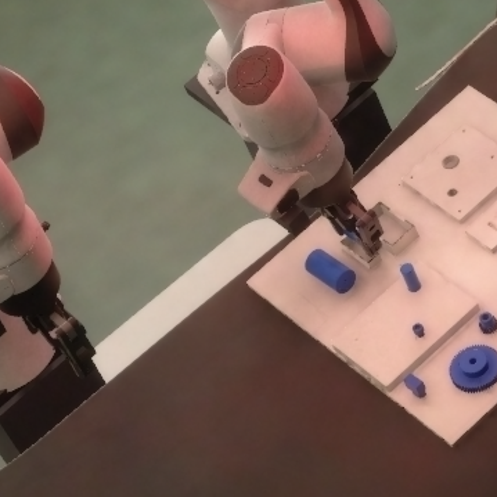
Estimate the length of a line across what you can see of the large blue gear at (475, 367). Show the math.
Actual span: about 5.1 cm
Edges: (465, 350), (487, 387)
Span in pixels = sqrt((487 - 465)^2 + (387 - 350)^2) = 43 px
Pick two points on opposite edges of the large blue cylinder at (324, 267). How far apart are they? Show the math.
Actual span: about 6.5 cm
Edges: (308, 256), (352, 286)
Span in pixels = sqrt((352 - 308)^2 + (286 - 256)^2) = 53 px
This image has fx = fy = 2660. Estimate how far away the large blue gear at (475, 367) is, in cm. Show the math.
Distance from the camera = focal length * actual span / span in pixels = 2660 * 5.1 / 43 = 315.5 cm
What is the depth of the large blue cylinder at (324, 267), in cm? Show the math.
Distance from the camera = focal length * actual span / span in pixels = 2660 * 6.5 / 53 = 326.2 cm
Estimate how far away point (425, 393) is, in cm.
306.5
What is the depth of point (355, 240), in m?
3.207
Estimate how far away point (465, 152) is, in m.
3.273
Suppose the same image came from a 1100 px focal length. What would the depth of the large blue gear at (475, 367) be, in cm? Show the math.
Distance from the camera = focal length * actual span / span in pixels = 1100 * 5.1 / 43 = 130.5 cm
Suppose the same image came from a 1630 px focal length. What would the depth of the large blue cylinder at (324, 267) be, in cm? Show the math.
Distance from the camera = focal length * actual span / span in pixels = 1630 * 6.5 / 53 = 199.9 cm
